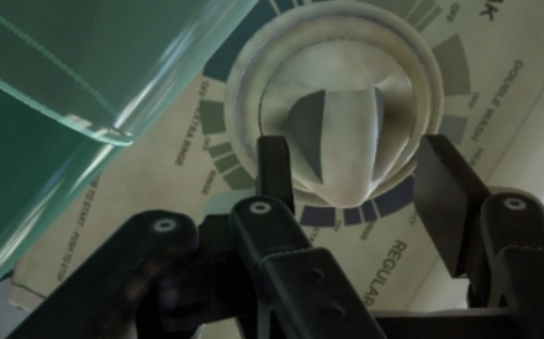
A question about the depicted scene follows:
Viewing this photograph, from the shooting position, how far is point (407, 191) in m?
0.23

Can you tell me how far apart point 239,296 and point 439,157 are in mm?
62

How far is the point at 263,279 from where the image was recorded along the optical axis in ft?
0.33

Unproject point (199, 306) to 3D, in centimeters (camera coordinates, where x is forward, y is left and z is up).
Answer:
(12.1, 1.4, -2.6)

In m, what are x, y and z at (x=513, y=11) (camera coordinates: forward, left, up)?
(0.202, -0.079, 0.051)

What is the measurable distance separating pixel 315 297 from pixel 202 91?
0.13 m

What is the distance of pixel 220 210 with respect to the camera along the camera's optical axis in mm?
133

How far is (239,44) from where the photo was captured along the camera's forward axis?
203mm

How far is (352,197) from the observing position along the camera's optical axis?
19.6cm

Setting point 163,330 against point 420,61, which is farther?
point 420,61

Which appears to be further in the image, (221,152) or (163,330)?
(221,152)

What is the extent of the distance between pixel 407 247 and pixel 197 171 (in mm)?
87

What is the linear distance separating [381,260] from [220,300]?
0.13 metres

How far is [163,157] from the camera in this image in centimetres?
22.1

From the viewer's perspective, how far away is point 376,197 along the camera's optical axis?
22.9cm

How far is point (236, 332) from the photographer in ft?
0.83

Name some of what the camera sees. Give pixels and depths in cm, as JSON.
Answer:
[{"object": "washer timer knob", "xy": [350, 65], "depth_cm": 18.3}]
